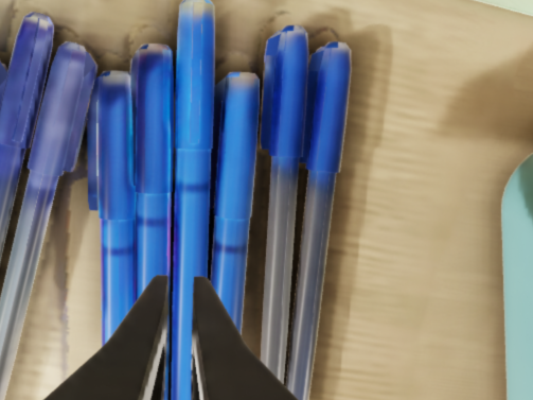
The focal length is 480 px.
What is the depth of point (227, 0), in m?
0.160
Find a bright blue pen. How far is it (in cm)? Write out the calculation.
Location: (121, 196)
Endpoints: (89, 209), (135, 208)
Span in the image = sqrt((135 - 89)^2 + (209 - 208)^2) = 46 px
Real span: about 1.6 cm
Distance from the camera = focal length * real span / span in the image = 480 * 1.6 / 46 = 16.7 cm
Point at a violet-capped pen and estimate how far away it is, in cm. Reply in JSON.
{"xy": [4, 157], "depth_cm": 15.1}
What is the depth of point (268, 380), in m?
0.067
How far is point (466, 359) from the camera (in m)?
0.179
